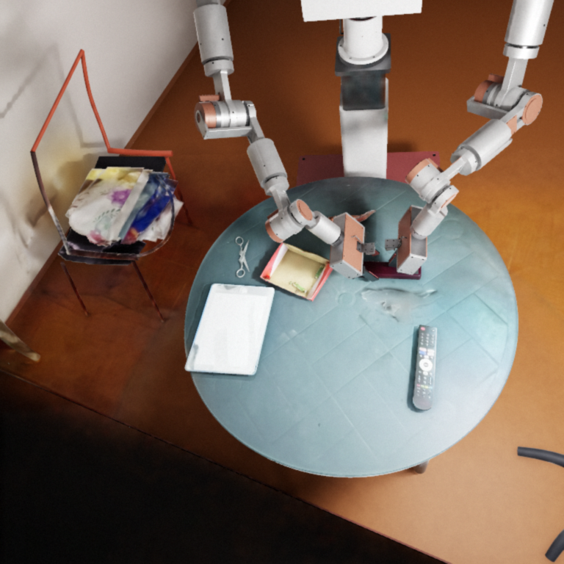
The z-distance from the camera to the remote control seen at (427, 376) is 1.3 meters.
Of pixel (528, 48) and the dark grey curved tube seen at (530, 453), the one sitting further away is the dark grey curved tube seen at (530, 453).
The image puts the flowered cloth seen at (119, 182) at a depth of 2.1 meters.
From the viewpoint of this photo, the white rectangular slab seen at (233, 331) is 1.5 meters away.
